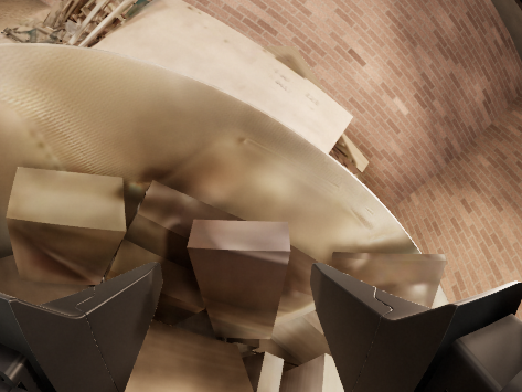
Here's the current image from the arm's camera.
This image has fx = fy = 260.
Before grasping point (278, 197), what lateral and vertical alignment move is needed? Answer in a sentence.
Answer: The planar move that aligns the end effector with point (278, 197) is 0.026 m right and 0.018 m up.
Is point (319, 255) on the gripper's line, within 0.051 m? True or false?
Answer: false
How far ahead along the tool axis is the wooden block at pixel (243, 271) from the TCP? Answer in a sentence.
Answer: In the gripper's forward direction, the gap from the tips to the wooden block at pixel (243, 271) measures 0.008 m.
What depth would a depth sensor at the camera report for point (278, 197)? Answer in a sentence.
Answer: From the viewpoint of this photo, point (278, 197) is 0.168 m away.
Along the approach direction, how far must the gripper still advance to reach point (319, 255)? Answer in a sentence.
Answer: Point (319, 255) lies ahead of the gripper tips, along the gripper axis, by 0.089 m.
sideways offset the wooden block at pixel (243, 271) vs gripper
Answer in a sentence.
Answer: Seen from the wrist camera, the wooden block at pixel (243, 271) is offset from the fingertips by 0.003 m right.
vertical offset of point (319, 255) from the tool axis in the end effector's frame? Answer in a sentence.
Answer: The TCP, moving up or down in gripper coordinates to center on point (319, 255), needs to go 0.035 m down.
